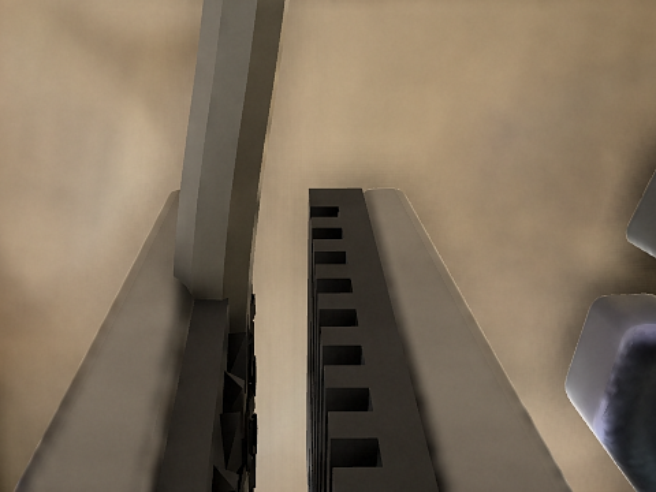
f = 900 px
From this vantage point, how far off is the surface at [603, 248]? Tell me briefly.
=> The distance between the lens and the surface at [603, 248] is 93 mm.
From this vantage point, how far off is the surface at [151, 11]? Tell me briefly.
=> The distance between the lens and the surface at [151, 11] is 87 mm.
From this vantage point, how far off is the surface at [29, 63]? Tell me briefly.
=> The distance between the lens and the surface at [29, 63] is 88 mm.
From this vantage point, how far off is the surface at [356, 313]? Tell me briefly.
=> The distance between the lens and the surface at [356, 313] is 49 mm.
